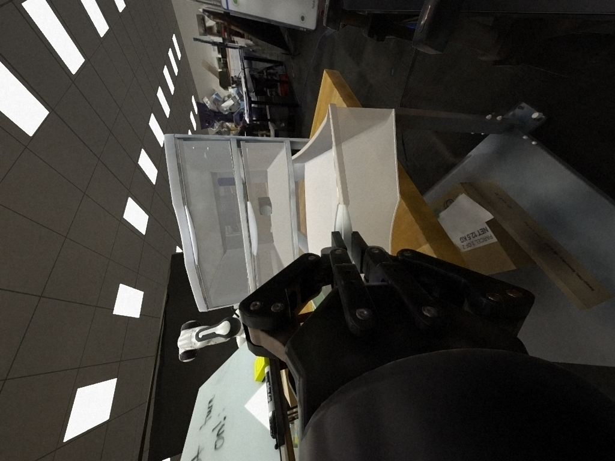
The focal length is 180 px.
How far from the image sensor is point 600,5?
0.105 m

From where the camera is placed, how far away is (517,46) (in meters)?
0.178

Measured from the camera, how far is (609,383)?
520 mm

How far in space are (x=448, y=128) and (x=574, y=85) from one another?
35.3 cm

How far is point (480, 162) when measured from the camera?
70.6cm

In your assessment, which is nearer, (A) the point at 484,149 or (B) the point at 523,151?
(B) the point at 523,151

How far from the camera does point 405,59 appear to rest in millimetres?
1029

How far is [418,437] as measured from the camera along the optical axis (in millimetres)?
27

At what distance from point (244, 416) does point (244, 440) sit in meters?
0.043

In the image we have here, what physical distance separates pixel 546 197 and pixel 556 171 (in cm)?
7.7

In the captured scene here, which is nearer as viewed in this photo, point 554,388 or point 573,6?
point 554,388

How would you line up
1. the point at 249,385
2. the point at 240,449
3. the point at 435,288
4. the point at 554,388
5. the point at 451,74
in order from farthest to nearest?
the point at 451,74 → the point at 249,385 → the point at 240,449 → the point at 435,288 → the point at 554,388

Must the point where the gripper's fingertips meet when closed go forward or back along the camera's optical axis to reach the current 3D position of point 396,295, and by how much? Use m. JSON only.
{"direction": "back", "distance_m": 0.087}

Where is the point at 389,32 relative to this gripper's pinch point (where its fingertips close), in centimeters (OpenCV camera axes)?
(12.6, -39.8, 18.6)

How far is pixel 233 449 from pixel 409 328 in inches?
20.79

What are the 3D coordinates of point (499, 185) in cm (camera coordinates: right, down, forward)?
(69.7, -16.2, 65.7)

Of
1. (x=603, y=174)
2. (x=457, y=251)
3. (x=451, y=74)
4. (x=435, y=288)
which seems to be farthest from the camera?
(x=451, y=74)

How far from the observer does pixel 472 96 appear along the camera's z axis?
750 millimetres

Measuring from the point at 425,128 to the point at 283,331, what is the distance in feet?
2.222

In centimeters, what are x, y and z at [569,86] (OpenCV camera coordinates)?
(76.4, -41.9, 52.9)

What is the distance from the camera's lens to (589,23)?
178 millimetres

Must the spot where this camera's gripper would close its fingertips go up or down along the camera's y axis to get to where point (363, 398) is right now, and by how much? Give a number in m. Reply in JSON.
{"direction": "down", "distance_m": 0.022}

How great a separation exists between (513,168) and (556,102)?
20.0cm

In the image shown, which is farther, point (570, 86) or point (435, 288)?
point (570, 86)

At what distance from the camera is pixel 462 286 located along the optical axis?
0.092 metres

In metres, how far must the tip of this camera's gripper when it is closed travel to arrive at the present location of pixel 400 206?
0.147

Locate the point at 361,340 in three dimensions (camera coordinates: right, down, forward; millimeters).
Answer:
(20, 40, 66)
